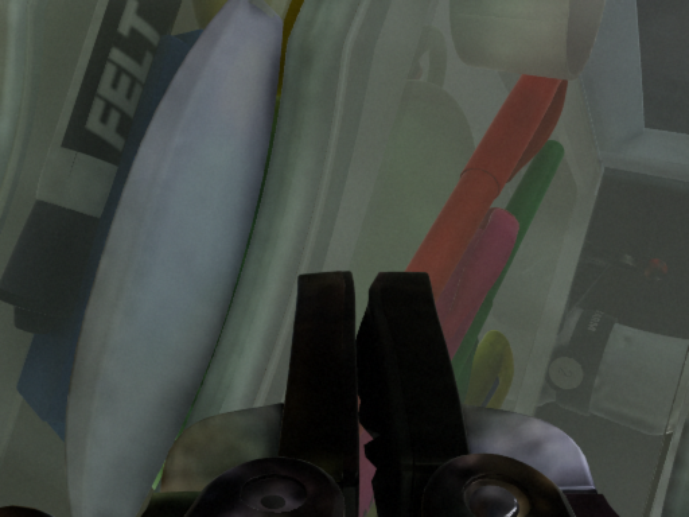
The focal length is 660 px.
What's nearer the camera in this picture, the spot at pixel (303, 81) or the spot at pixel (307, 323)?
The spot at pixel (307, 323)
Let me know the depth of the spot at pixel (327, 383). Roughly is fine.
7 cm
How far does the spot at pixel (102, 259) lie from the point of view of this shot? Roughly is fine.
10 cm
Tell me how far it is between the spot at pixel (327, 383) and the spot at pixel (284, 129). Roughly is fine.
5 cm
What's the camera depth reading for the spot at pixel (284, 129)? Roughly is fine.
11 cm
Which is farther out, the spot at pixel (3, 67) or the spot at pixel (303, 422)?
The spot at pixel (3, 67)
